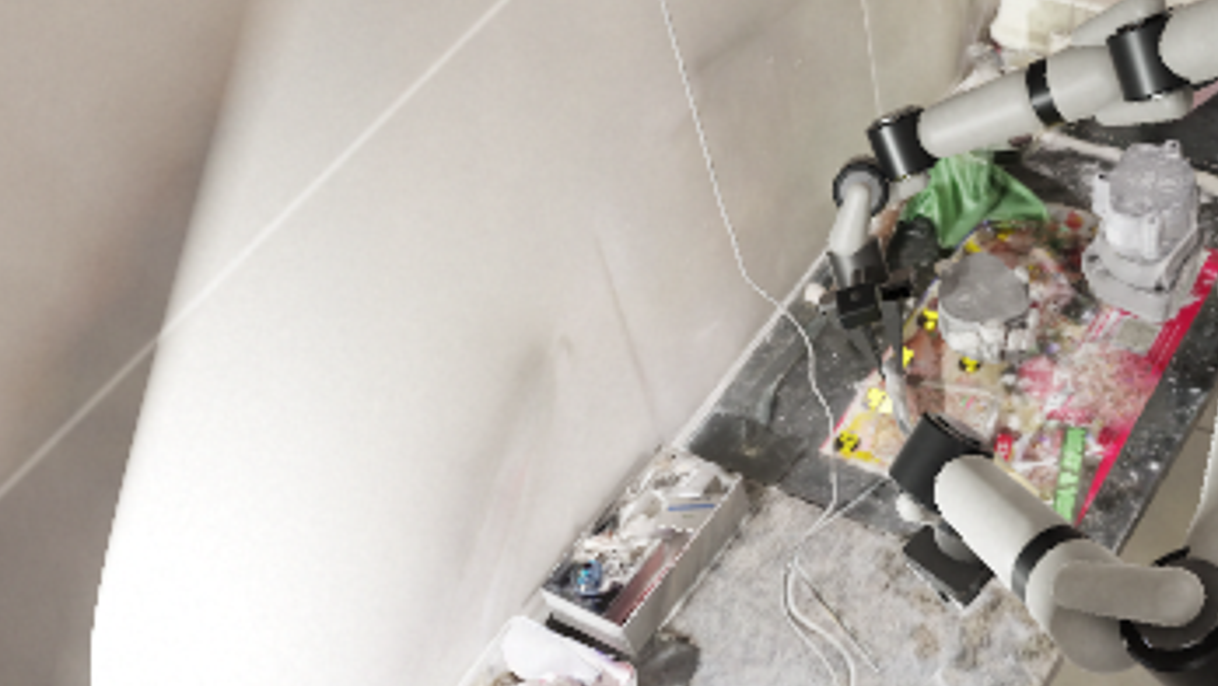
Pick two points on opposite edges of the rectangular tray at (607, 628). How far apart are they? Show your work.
True span ~ 21.8 cm
Opposite edges: (581, 629), (713, 463)
Span in the image = sqrt((713 - 581)**2 + (629 - 463)**2) = 212 px
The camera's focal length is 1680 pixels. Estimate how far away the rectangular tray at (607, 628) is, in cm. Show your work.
Distance from the camera = focal length * true span / span in the image = 1680 * 21.8 / 212 = 172.8 cm
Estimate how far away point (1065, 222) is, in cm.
190.3
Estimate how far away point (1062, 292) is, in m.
1.841
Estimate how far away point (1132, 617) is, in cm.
103.0
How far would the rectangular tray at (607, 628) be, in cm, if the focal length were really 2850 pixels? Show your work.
Distance from the camera = focal length * true span / span in the image = 2850 * 21.8 / 212 = 293.1 cm
